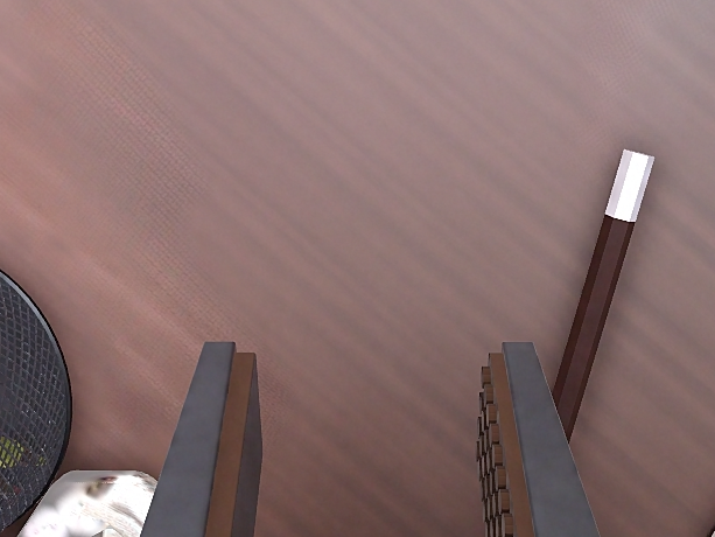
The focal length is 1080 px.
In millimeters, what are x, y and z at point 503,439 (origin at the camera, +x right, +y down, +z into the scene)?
(19, 22, 139)

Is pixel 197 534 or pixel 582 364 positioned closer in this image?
pixel 197 534

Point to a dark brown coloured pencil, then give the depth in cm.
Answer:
(596, 278), 26.1 cm

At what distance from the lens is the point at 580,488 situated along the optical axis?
131 millimetres

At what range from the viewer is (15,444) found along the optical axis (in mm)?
262

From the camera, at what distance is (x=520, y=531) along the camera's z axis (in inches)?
4.98

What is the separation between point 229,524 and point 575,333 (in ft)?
0.507

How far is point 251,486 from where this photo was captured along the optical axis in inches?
5.85

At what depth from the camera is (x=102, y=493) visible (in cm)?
28.9

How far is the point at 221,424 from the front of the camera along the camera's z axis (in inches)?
5.55

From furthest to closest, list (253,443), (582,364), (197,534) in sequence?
(582,364) → (253,443) → (197,534)

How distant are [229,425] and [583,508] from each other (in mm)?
46

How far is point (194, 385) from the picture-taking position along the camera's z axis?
5.78 inches

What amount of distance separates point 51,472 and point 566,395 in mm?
140

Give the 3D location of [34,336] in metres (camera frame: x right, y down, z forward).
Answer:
(-0.087, 0.018, 0.292)

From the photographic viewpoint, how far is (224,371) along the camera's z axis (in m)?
0.149

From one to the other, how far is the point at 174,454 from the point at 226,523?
13mm
